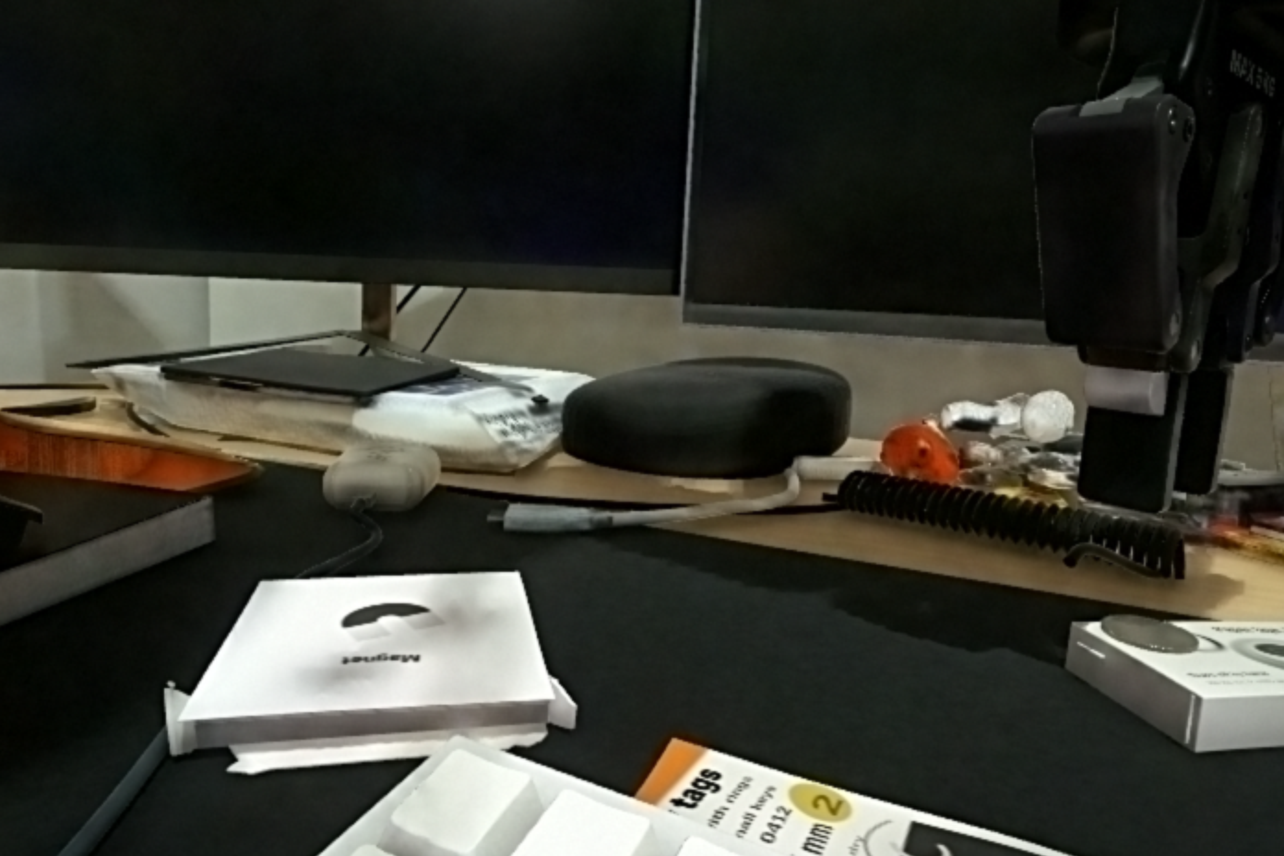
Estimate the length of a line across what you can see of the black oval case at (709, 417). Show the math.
Physical span: about 19.0 cm
Edge pixels: (560, 417), (850, 417)
Span in pixels = 850 - 560 = 290 px
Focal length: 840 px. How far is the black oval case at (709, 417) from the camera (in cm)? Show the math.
Depth = focal length * physical span / span in pixels = 840 * 19.0 / 290 = 55.0 cm
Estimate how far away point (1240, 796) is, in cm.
19.6
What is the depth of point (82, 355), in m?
0.94
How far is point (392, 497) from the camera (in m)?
0.38
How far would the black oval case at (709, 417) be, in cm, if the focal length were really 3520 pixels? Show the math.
Depth = focal length * physical span / span in pixels = 3520 * 19.0 / 290 = 230.6 cm
